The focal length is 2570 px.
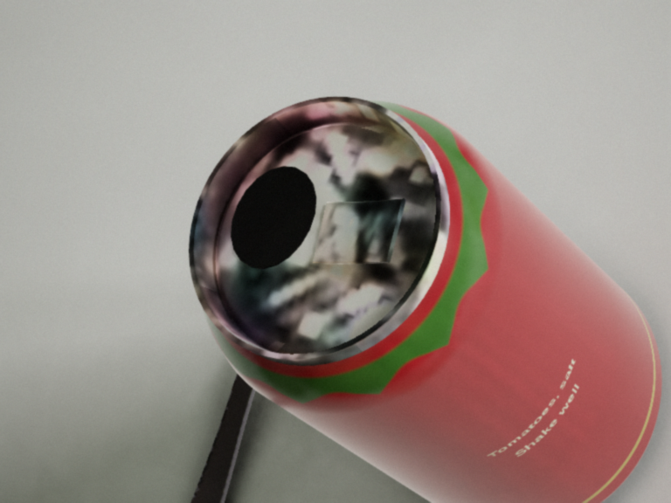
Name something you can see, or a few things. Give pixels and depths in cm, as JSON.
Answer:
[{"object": "red can", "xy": [377, 230], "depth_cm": 49.3}]

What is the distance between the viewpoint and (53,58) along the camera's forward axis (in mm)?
703

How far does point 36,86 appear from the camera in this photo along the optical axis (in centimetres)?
70.2

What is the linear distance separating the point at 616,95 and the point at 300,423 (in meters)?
0.11

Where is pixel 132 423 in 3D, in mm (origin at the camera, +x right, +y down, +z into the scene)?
(-51, 44, 652)

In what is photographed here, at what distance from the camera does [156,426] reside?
648mm

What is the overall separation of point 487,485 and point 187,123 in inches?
6.55

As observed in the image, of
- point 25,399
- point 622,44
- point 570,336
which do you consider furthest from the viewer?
point 25,399

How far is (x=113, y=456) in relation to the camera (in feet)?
2.14

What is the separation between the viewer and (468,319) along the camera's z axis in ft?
1.63

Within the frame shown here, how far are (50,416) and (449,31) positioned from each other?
14.2 centimetres

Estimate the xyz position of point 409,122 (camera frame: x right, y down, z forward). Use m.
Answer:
(0.015, -0.025, 0.507)

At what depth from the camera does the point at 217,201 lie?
20.36 inches

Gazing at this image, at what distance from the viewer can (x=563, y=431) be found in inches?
21.48

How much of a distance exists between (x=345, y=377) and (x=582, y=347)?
6.6cm

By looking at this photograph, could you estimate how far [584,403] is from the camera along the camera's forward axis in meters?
0.55

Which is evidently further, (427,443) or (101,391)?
(101,391)

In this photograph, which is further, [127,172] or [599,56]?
[127,172]
